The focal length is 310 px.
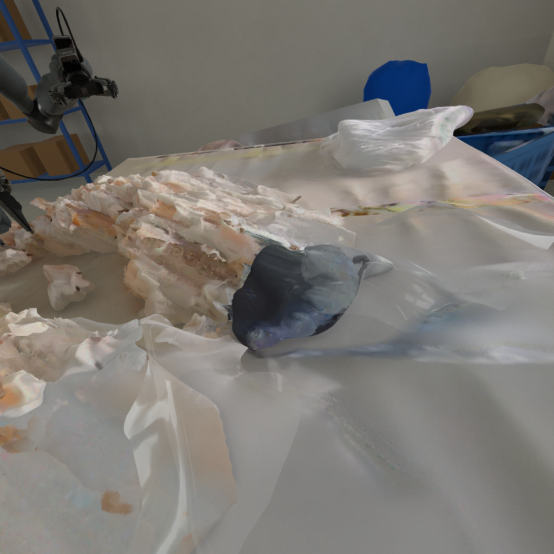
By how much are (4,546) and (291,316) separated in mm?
275

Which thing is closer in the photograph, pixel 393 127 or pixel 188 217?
pixel 188 217

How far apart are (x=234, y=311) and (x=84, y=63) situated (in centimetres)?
95.6

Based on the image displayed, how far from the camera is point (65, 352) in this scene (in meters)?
0.280

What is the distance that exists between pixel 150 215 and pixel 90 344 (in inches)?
9.16

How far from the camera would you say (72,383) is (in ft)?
0.802

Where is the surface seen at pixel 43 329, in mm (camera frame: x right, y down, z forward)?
(-226, 51, 298)

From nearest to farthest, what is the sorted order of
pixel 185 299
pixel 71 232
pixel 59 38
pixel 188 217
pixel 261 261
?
pixel 261 261 < pixel 185 299 < pixel 188 217 < pixel 71 232 < pixel 59 38

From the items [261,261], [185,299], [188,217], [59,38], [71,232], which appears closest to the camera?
[261,261]

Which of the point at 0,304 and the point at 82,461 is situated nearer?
the point at 82,461

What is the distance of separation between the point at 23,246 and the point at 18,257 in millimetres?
41

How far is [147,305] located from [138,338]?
16.0 centimetres

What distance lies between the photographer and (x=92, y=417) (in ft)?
0.775

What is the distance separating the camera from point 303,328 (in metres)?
0.340

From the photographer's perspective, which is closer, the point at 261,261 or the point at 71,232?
the point at 261,261

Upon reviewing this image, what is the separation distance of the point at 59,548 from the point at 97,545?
1.30 inches

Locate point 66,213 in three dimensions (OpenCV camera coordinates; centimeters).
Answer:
(-38.2, -11.5, 55.9)

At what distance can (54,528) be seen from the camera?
20.4cm

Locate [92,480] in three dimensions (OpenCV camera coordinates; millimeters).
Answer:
(-123, 136, 206)

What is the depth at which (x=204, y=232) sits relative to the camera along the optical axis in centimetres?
45.1

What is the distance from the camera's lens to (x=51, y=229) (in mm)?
578

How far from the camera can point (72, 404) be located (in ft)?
0.769

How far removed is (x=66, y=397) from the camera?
23.5 centimetres
